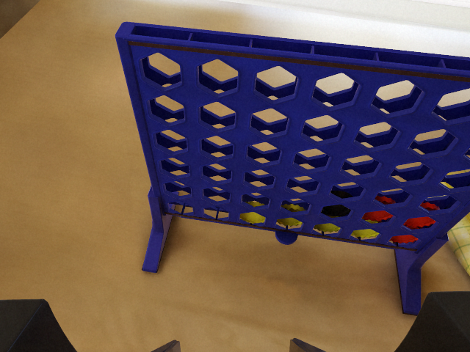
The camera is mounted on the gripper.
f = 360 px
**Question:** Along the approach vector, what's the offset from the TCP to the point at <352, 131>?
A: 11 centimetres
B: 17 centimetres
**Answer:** A

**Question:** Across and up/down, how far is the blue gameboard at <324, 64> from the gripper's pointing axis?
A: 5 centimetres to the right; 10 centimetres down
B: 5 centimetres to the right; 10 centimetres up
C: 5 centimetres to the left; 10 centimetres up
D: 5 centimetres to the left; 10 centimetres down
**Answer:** B

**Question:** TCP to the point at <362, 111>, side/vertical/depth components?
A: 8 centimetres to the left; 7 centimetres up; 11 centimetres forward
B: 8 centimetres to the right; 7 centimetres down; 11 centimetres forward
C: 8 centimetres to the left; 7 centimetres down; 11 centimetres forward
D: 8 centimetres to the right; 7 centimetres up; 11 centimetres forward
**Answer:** D

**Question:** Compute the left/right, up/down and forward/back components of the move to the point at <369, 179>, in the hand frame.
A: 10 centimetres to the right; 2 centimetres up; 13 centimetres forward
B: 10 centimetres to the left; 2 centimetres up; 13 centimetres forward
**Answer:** A

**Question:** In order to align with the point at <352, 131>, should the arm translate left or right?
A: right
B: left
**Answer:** A

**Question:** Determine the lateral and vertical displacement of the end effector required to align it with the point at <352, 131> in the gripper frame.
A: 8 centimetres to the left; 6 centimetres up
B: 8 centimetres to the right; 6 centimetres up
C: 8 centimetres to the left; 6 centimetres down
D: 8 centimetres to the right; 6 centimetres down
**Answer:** B

